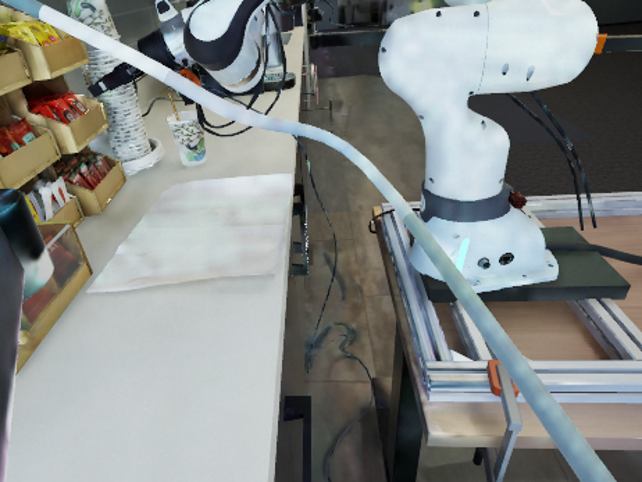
Work out which of the point at <588, 392> and the white sheet at <232, 222> is closer to the camera. Reply in plain English. Answer: Of the point at <588, 392> and the white sheet at <232, 222>, the one in front from the camera's view is the point at <588, 392>.
How much distance separates the camera from the point at <537, 18>? A rough figure will do. Reply in plain English. Answer: The distance between the lens and the point at <537, 18> is 20 inches.
How far off is the point at <40, 254> from whoever took this picture? A rough figure will do. Reply in plain English. Answer: Relative to the camera, the point at <40, 254> sits at a depth of 6 inches.
Could you figure out which of the point at <109, 167> and the point at <10, 343> is farther away? Reply in plain English. Answer: Checking the point at <109, 167> against the point at <10, 343>, the farther from the camera turns out to be the point at <109, 167>.
Depth-wise, which is further back, the point at <178, 185> or the point at <361, 217>? Reply in plain English. Answer: Depth comparison of the point at <178, 185> and the point at <361, 217>: the farther is the point at <361, 217>.
